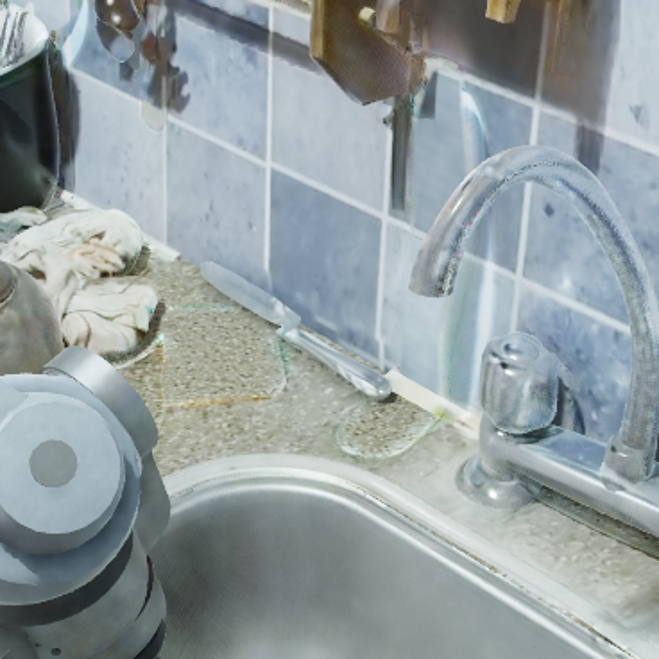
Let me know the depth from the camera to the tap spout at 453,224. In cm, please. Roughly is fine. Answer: 68
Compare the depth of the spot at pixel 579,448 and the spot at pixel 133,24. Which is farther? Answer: spot at pixel 133,24
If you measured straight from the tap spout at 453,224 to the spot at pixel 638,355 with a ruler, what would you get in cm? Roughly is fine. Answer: 21
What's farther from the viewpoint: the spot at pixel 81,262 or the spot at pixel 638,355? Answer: spot at pixel 81,262
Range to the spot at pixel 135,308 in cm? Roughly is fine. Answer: 109
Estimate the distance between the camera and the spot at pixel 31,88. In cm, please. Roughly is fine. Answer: 119
